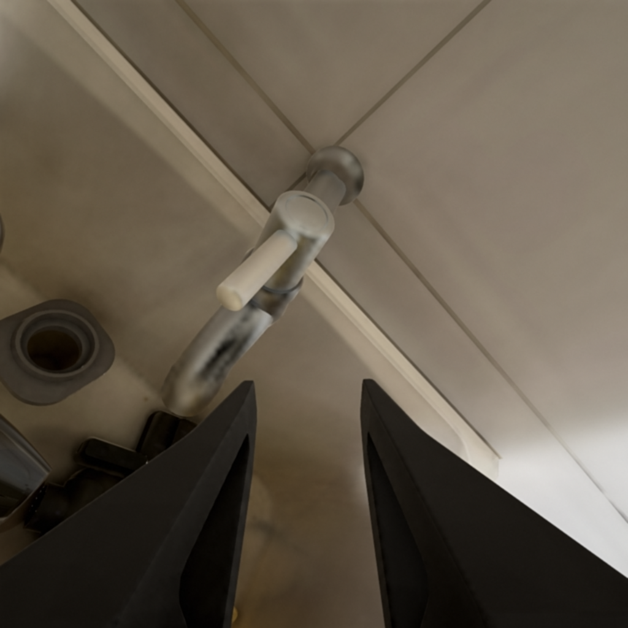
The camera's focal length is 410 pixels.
Estimate depth: the spot at pixel 503,271. (in inches) Answer: Somewhere near 10.5 in.
i need the depth for the spot at pixel 222,412
(in inches) Answer: 3.6 in or so.
Let me know the depth of the wall tap near 208,372. (in inches) Answer: The depth is 6.3 in.
Could you tell me how far apart the grey vacuum filter near 62,340 and the spot at pixel 503,271 really are, in inches? Answer: They're about 15.2 in apart.
Tell me if the spot at pixel 277,14 is farther away than the grey vacuum filter near 62,340. Yes or no? Answer: No
quick q: the spot at pixel 354,15 under 5 in from the cam? Yes or no? Answer: No
Which has more distance from the camera: the spot at pixel 267,13 or the spot at pixel 143,192? Answer: The spot at pixel 143,192 is more distant.
